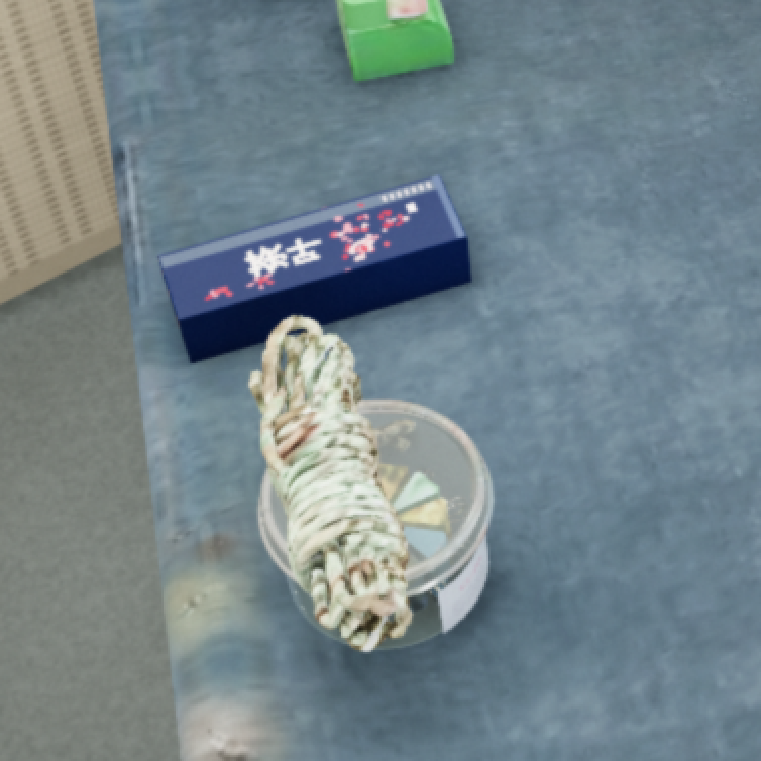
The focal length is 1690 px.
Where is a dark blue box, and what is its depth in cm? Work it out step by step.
Location: (342, 253)
Opposite edges: (173, 310), (461, 226)
Apparent span = √((461 - 173)² + (310 - 226)²) = 300 px
True span ≈ 15.4 cm
Distance = focal length × true span / apparent span = 1690 × 15.4 / 300 = 86.8 cm
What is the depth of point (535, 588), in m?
0.764
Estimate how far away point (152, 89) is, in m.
1.036
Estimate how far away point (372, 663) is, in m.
0.748
